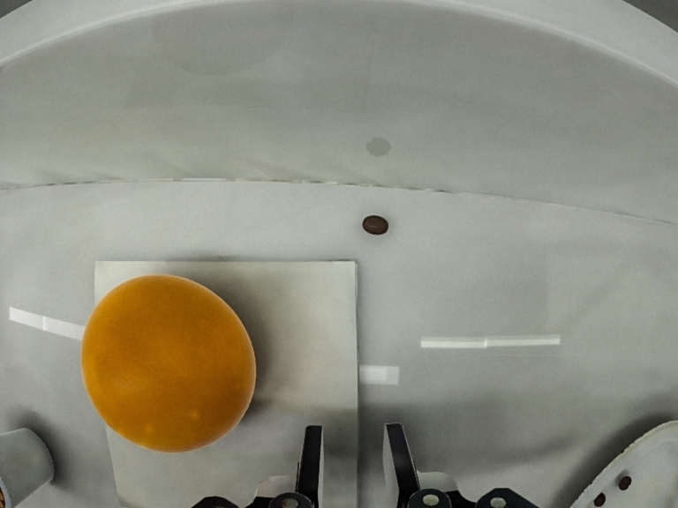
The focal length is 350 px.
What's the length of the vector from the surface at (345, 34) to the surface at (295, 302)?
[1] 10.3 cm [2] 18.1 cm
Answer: [1]
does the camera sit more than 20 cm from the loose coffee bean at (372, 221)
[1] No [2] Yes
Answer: [1]
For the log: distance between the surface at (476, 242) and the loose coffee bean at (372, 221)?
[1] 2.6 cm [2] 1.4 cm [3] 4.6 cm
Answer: [3]
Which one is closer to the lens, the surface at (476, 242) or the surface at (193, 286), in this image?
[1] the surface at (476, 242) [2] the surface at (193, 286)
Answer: [2]
